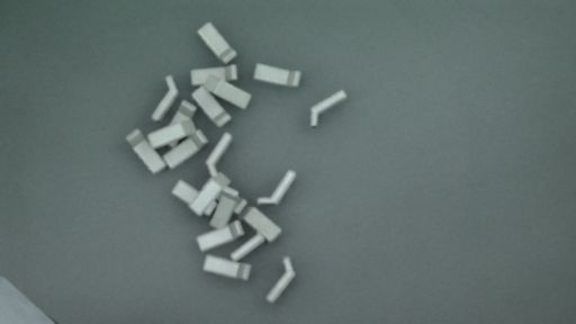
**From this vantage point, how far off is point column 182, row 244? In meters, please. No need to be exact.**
0.49 meters

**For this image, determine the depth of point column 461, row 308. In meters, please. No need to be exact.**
0.49 meters

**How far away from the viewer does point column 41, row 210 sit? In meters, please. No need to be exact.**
0.50 meters

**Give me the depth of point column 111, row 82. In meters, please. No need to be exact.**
0.50 meters

